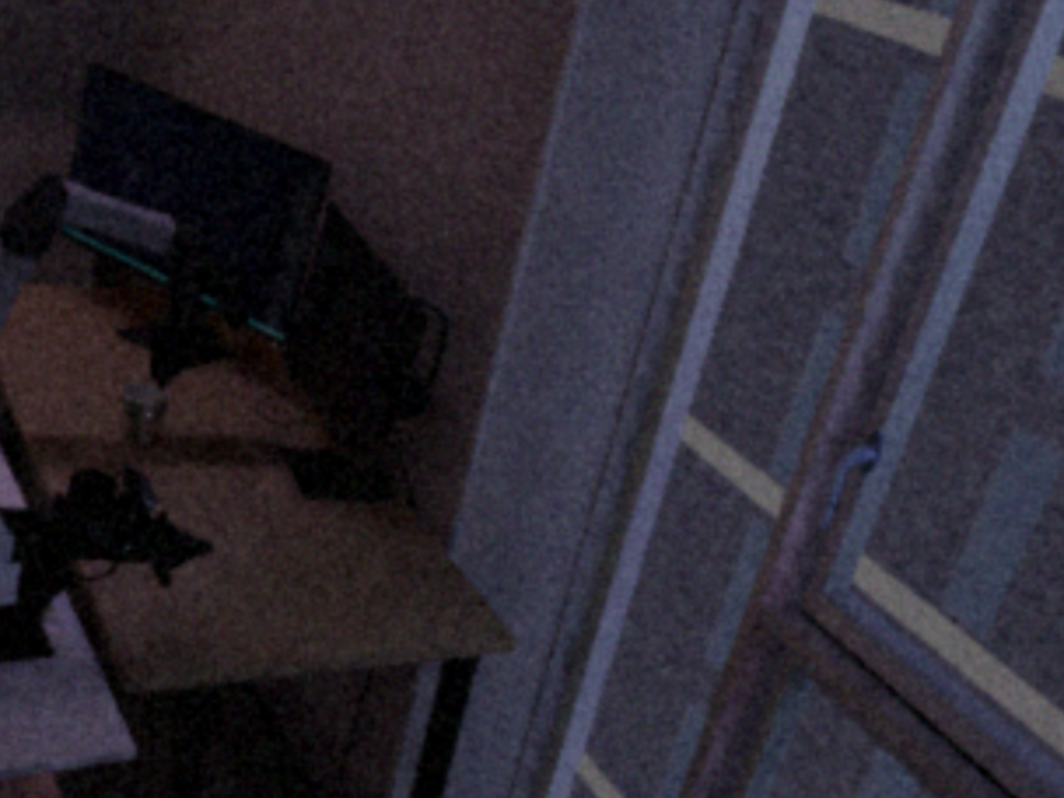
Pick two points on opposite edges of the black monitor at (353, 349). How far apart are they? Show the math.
Real span ~ 43.6 cm
Endpoints: (326, 499), (372, 249)
Span in pixels = sqrt((372 - 326)**2 + (499 - 249)**2) = 254 px
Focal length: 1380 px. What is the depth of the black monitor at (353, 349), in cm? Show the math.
Distance from the camera = focal length * real span / span in pixels = 1380 * 43.6 / 254 = 236.9 cm
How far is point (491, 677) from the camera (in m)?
2.518
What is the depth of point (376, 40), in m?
2.529
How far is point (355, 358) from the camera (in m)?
2.285
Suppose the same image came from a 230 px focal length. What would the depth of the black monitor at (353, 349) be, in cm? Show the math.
Distance from the camera = focal length * real span / span in pixels = 230 * 43.6 / 254 = 39.5 cm
